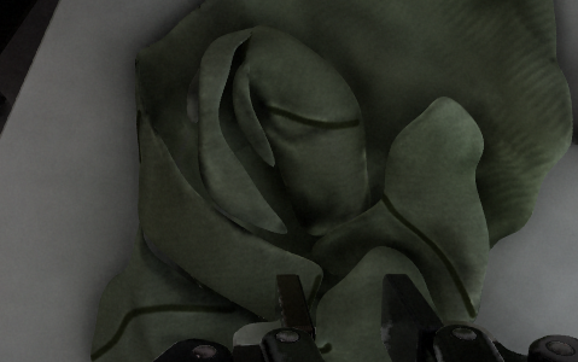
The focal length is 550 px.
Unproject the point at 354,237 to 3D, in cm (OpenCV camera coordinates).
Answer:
(3.4, 2.9, 28.7)

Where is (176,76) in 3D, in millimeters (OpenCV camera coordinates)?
(-58, -54, 283)

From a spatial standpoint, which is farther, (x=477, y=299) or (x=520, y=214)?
(x=520, y=214)

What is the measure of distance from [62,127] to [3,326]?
12.9 cm

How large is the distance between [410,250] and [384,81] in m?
0.090

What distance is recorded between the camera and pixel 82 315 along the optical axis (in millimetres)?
320

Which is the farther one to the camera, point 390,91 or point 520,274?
point 520,274

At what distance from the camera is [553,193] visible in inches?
12.57

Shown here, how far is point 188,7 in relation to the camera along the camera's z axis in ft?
0.936

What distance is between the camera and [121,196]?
30.5cm

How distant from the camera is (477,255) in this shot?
26.4 cm

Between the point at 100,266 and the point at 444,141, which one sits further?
the point at 100,266

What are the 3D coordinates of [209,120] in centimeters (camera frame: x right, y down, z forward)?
(-3.6, -2.8, 24.7)

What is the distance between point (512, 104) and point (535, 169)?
35mm

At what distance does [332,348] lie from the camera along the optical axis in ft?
0.869

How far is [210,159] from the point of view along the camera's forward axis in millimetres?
245

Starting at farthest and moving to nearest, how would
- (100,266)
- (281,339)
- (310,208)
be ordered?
1. (100,266)
2. (310,208)
3. (281,339)

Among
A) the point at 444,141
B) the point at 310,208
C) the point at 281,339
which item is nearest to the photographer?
the point at 281,339

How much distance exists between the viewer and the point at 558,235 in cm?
32.5

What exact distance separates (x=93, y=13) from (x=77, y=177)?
0.294ft

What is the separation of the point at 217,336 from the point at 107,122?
13.0 centimetres

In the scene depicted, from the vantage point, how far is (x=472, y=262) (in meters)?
0.266

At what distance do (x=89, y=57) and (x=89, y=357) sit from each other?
0.180 m
